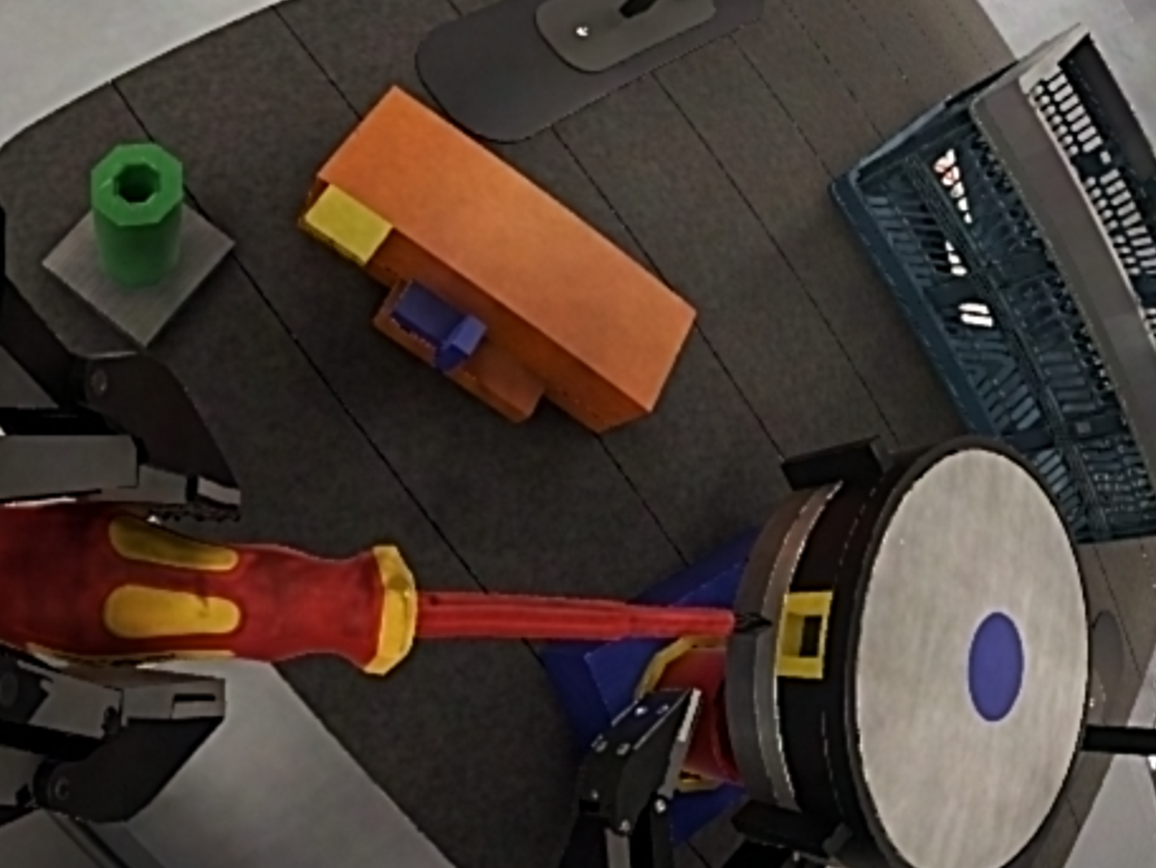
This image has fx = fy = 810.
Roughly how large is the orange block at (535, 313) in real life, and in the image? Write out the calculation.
Actual span ≈ 15.5 cm
Endpoints: (326, 164), (656, 399)
Span in the image = √((656 − 326)² + (399 − 164)²) = 405 px
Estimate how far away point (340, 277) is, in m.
0.313
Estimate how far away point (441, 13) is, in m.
0.349
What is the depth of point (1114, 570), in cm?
56.4
